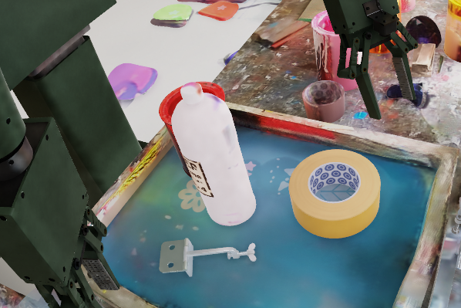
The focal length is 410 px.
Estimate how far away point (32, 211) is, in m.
0.232
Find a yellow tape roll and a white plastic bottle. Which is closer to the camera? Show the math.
Yellow tape roll: pixel (365, 182), depth ≈ 60.0 cm
White plastic bottle: pixel (211, 166), depth ≈ 53.9 cm
Depths: 53.9 < 60.0
Closer: white plastic bottle
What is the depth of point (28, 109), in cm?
69.8
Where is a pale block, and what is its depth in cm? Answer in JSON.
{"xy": [424, 62], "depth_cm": 84.9}
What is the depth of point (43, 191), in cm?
25.0
